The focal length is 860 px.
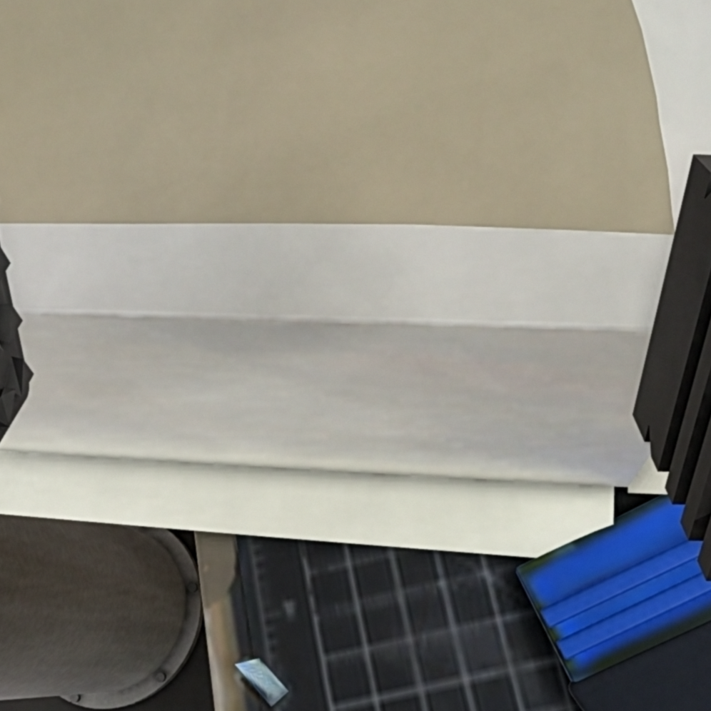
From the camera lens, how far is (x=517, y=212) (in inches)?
4.50

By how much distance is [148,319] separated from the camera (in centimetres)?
11.9

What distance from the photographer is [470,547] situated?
19.2cm

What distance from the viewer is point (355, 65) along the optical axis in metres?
0.127

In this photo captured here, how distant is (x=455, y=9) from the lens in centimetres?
12.8

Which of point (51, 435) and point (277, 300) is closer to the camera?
point (277, 300)

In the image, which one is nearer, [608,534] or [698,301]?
[698,301]

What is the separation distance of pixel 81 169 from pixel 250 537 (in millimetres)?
105

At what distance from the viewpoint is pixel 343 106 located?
0.125 metres

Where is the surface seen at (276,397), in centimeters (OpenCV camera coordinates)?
(-1.4, 0.7, 14.9)

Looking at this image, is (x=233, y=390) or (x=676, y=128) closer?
(x=676, y=128)

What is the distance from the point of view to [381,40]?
0.128 meters

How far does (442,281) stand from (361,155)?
23 mm

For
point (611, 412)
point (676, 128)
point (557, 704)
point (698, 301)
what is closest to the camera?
point (698, 301)

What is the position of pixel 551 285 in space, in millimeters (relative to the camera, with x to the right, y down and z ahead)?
(25, -9, 110)

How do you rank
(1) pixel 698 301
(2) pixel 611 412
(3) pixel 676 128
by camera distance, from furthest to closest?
(2) pixel 611 412
(3) pixel 676 128
(1) pixel 698 301

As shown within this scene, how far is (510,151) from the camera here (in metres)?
0.118

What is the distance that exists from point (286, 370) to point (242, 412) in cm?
3.0

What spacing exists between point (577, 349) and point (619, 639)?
91 mm

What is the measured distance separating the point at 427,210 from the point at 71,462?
13.3 cm

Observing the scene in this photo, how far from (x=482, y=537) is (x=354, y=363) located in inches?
3.15

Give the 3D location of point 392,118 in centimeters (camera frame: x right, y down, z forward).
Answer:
(0.5, -3.4, 12.3)

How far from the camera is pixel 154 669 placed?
939 millimetres
